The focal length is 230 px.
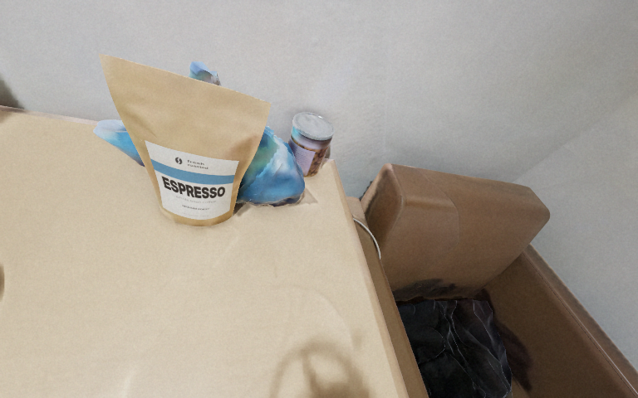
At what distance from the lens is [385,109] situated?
1.747ft

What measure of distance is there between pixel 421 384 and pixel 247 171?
476 millimetres

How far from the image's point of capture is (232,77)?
423mm

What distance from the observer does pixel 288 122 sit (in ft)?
1.693

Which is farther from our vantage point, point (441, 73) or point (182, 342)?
point (441, 73)

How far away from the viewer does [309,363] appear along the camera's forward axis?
29.6 centimetres

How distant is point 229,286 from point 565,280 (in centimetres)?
100.2

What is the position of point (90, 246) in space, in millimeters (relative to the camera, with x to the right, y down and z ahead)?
(-304, 63, 300)

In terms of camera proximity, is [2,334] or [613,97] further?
[613,97]

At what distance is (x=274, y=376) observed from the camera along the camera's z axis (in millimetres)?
276

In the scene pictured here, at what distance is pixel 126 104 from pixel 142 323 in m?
0.249

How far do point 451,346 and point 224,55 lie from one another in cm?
84.4

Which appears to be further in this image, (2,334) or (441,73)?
(441,73)

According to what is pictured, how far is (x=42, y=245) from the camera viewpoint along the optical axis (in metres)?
0.285

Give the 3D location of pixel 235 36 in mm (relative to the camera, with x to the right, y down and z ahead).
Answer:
(-139, -270, 376)

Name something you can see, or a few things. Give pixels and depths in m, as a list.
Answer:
- brown paper pouch (201, 172): 0.288 m

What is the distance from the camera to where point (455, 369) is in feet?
1.722

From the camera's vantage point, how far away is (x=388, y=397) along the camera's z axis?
0.986 feet
